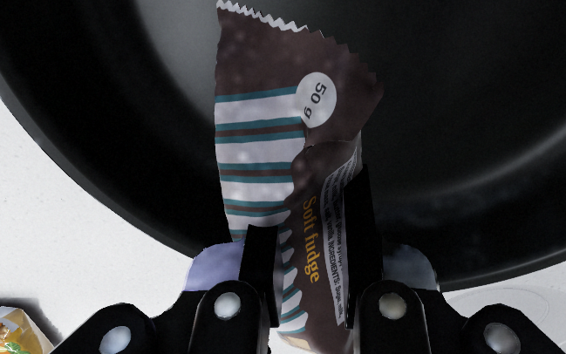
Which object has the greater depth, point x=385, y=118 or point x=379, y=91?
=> point x=385, y=118
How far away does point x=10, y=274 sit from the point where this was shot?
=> 33.1cm
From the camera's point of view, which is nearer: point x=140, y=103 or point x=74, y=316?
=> point x=140, y=103
